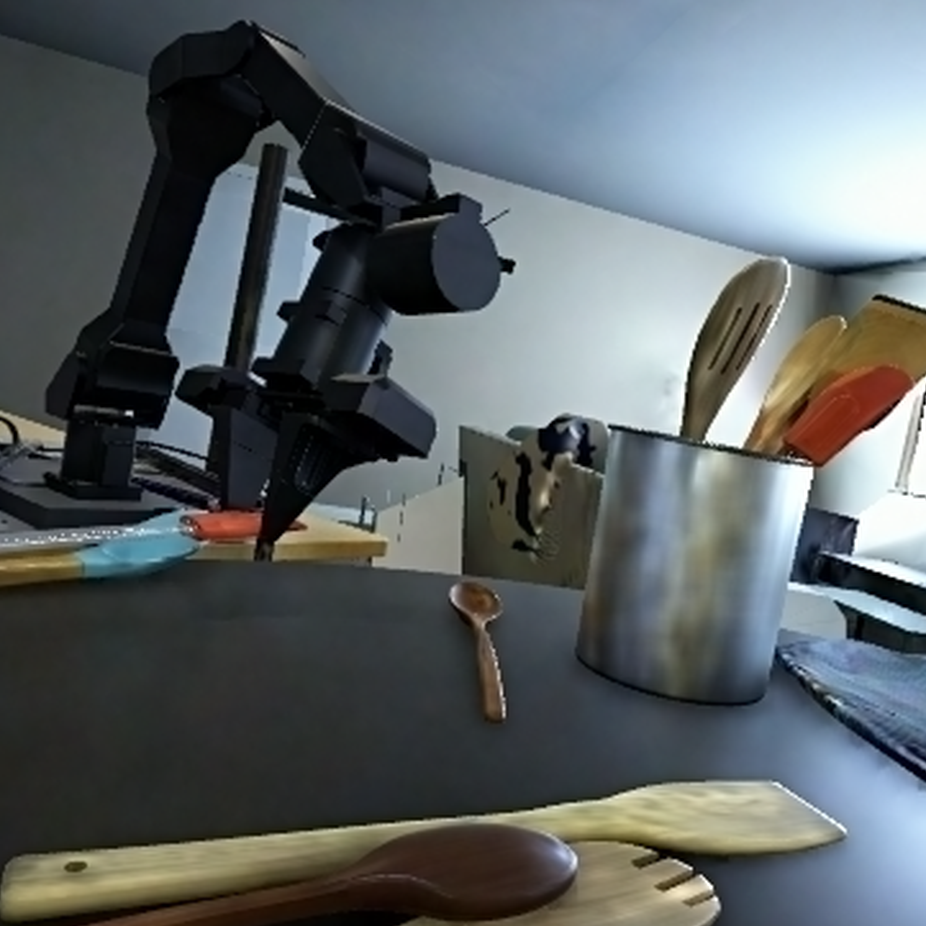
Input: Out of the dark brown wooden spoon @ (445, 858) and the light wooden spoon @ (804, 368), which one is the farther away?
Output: light wooden spoon
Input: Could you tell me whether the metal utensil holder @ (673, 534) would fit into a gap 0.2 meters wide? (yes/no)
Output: yes
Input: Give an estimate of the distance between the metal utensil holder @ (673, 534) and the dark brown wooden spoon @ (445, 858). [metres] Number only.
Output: 0.281
